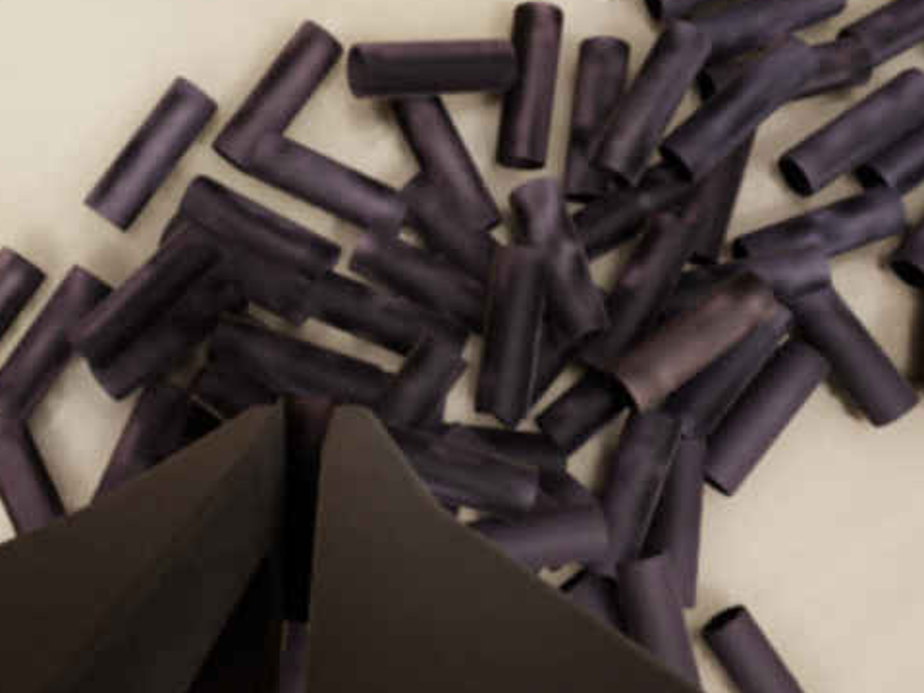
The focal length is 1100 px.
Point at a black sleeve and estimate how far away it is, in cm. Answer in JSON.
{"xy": [135, 176], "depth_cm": 13.7}
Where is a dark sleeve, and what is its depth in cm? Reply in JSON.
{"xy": [660, 377], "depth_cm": 12.4}
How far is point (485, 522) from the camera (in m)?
0.124
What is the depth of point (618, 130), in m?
0.133
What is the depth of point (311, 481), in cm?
10.0
